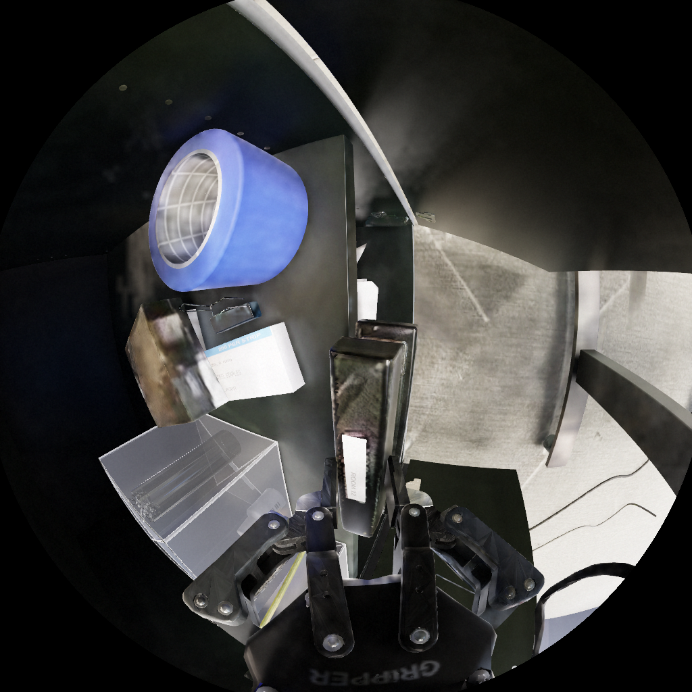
[request] How far is the cardboard box at x=164, y=328 located from the binder clip at x=241, y=316 in cm? Just the number.
[reply] 7.9
[request] Please give distance of the surface at x=111, y=493 from the blue tape roll at x=206, y=219. Measure in cm. Just the number.
[reply] 65.8
[request] How far from the camera would you say the cardboard box at x=164, y=328 is in cm? Just the number.
[reply] 18.7
[request] From this vantage point, how far off is the long black block at x=378, y=359 in cm? Just the number.
[reply] 9.5
[request] How far is the surface at x=541, y=394 located from the long black block at x=378, y=359 in cm? Just the number.
[reply] 70.5
[request] Which is nearer in depth, the surface at x=373, y=447 or the blue tape roll at x=206, y=219?
[reply] surface at x=373, y=447
[request] Which has the lower depth value, the binder clip at x=241, y=316 or the surface at x=541, y=394?
[reply] binder clip at x=241, y=316
[request] Straight-line distance, the surface at x=419, y=180 to the surface at x=387, y=390 in cm? Just the number.
[reply] 24.2
